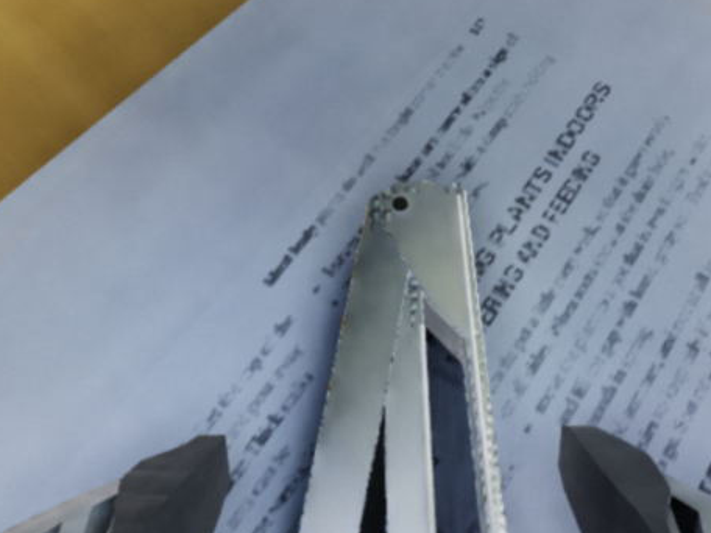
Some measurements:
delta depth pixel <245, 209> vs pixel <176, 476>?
Roughly 2.2 in.
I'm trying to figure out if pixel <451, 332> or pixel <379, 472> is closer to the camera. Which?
Pixel <379, 472>, I think.
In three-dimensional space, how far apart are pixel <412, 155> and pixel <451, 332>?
It comes to 1.5 in.
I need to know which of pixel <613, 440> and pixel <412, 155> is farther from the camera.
Pixel <412, 155>, I'd say.
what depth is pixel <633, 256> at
Maybe 5.4 in.
